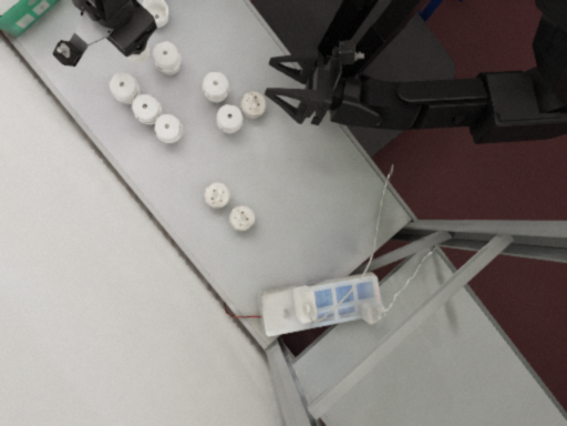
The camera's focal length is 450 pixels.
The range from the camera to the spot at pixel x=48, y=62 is 0.849 m.
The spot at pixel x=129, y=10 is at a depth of 0.627 m.
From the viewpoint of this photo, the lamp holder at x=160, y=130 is 0.812 m away.
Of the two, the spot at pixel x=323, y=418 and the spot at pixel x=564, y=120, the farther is the spot at pixel x=323, y=418.
